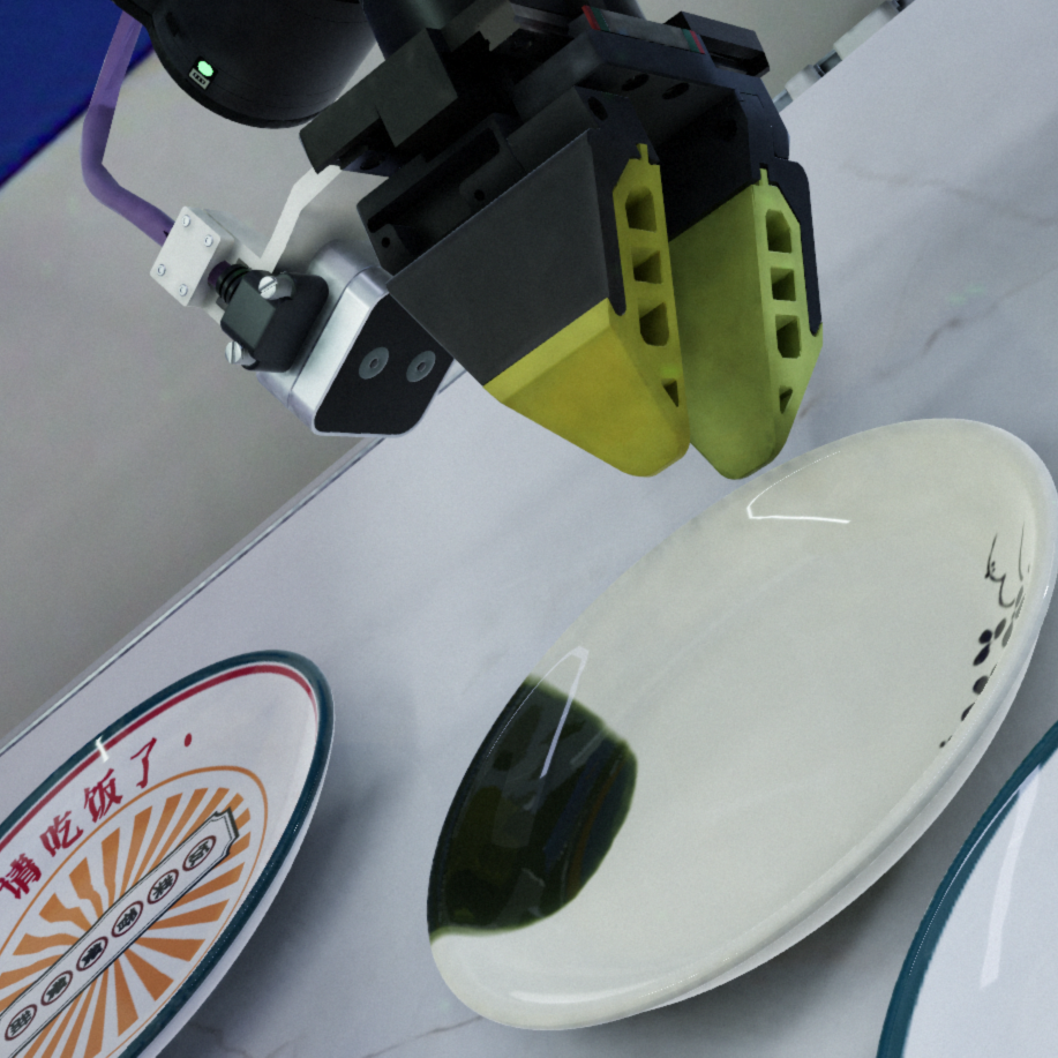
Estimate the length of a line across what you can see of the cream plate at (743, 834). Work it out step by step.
True size ≈ 15.0 cm
Edges: (469, 1007), (1029, 446)
Size in pixels = sqrt((1029 - 469)^2 + (1007 - 446)^2) = 793 px
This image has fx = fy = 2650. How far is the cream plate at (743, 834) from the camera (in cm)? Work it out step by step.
Depth = focal length * true size / size in pixels = 2650 * 15.0 / 793 = 50.1 cm
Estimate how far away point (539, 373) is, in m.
0.546
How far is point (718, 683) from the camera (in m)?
0.554
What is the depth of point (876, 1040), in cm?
44.3
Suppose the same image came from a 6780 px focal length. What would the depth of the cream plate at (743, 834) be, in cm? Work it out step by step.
Depth = focal length * true size / size in pixels = 6780 * 15.0 / 793 = 128.2 cm
